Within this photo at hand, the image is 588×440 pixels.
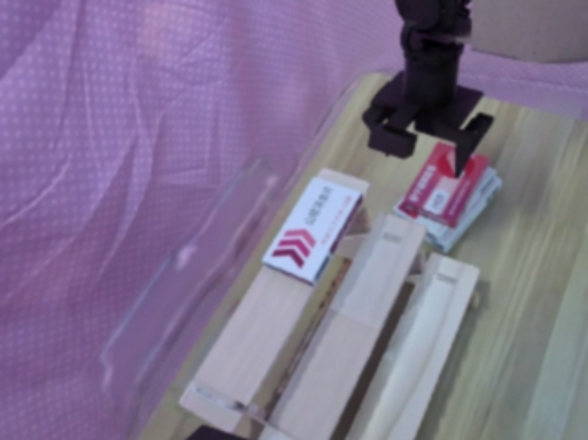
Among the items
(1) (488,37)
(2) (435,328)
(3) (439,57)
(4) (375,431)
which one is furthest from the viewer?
(2) (435,328)

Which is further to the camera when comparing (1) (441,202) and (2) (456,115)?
(1) (441,202)

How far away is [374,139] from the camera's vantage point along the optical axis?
0.54m

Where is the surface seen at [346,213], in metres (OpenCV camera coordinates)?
(0.059, -0.007, 0.587)

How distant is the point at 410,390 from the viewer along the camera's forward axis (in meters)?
0.61

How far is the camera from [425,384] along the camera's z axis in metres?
0.60

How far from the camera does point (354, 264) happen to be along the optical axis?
638mm

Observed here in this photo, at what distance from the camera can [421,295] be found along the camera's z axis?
0.66 metres

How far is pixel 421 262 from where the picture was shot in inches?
25.42

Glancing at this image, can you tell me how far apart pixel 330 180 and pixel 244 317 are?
0.612 feet

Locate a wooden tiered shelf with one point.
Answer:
(410, 357)

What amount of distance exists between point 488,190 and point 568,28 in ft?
1.12

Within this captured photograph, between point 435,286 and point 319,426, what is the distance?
0.22 metres

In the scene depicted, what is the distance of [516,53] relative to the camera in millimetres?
456

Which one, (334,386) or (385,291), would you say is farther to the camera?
(385,291)

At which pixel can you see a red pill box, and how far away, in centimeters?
(448, 200), 69.4 centimeters

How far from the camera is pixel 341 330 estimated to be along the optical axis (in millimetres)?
600

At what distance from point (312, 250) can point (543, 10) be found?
0.31m

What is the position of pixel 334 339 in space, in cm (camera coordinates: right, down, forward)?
(4.5, 13.1, 59.7)
